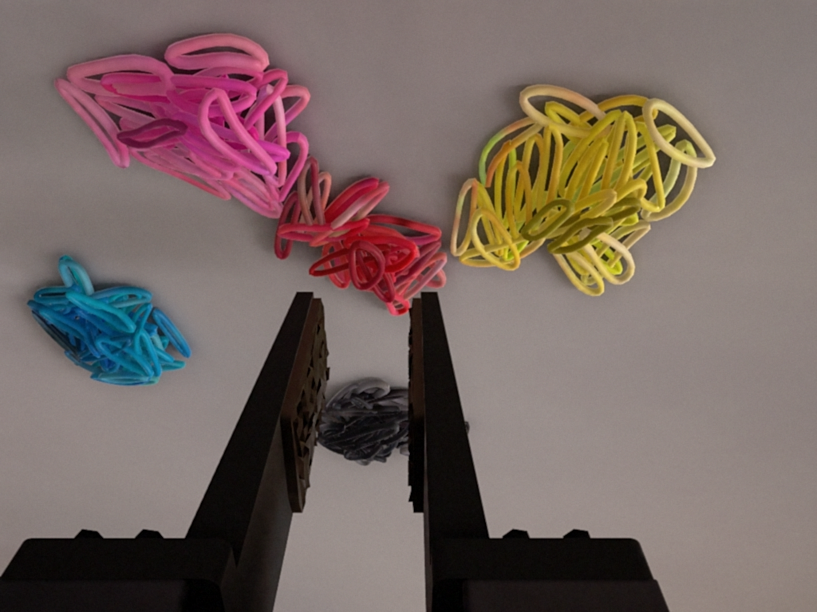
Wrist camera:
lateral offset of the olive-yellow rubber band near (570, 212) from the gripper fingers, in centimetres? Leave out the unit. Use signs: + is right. 4.9
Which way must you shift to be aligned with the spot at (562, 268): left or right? right
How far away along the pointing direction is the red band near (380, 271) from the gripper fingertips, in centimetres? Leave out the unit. 2.9
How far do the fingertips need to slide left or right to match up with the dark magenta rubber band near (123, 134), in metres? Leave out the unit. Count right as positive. -0.062
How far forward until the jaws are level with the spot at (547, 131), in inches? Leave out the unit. 0.7
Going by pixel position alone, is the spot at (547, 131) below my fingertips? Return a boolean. false
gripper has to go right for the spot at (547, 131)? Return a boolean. true
